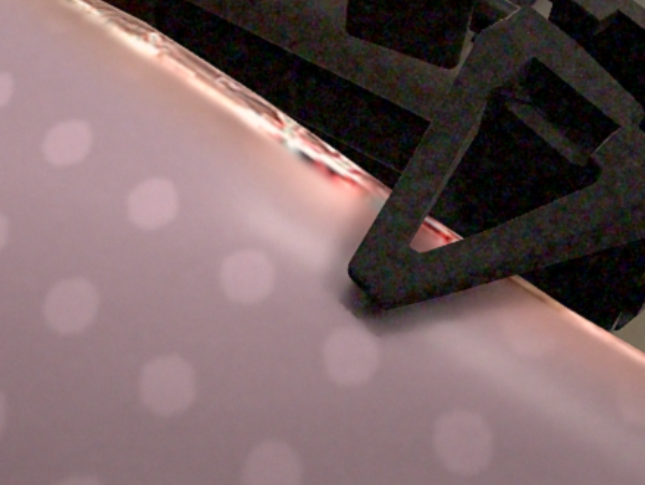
- Say whether the spot at pixel (335, 200) sits closer to the lens than the spot at pixel (209, 0) does.
- yes
- How far away from the viewer does the spot at pixel (423, 407) sit? Write numbers in words.
- two hundred thirty-four millimetres
- Which one's further back, the spot at pixel (206, 110) or the spot at pixel (644, 177)?
- the spot at pixel (206, 110)
- Distance from the spot at pixel (105, 284) to the spot at pixel (644, 177)? Write numbers in words.
- one hundred thirty-three millimetres
- How distant is the spot at pixel (209, 0) from the spot at pixel (335, 200)? Write numbers in words.
- six hundred eighty-six millimetres
- Tell me how far it is between the spot at pixel (428, 394) and the spot at pixel (423, 407). Write numbers in words.
- three millimetres
